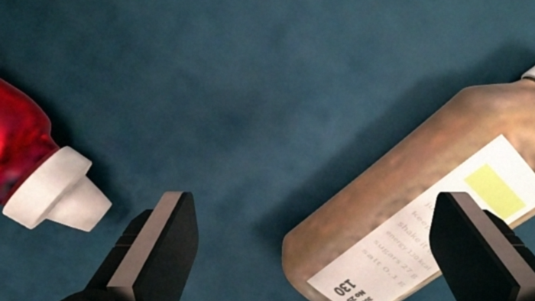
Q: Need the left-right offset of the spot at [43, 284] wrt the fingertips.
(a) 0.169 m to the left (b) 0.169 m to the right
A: (a) 0.169 m to the left
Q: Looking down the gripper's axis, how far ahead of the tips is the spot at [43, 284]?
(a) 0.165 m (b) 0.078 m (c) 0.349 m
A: (b) 0.078 m
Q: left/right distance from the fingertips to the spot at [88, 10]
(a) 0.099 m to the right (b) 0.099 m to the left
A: (b) 0.099 m to the left
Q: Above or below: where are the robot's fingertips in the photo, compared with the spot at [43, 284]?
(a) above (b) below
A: (a) above
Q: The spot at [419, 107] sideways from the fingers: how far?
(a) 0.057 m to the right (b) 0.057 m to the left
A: (a) 0.057 m to the right
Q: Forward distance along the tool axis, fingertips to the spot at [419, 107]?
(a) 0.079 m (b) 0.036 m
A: (a) 0.079 m
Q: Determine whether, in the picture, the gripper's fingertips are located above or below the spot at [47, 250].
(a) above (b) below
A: (a) above
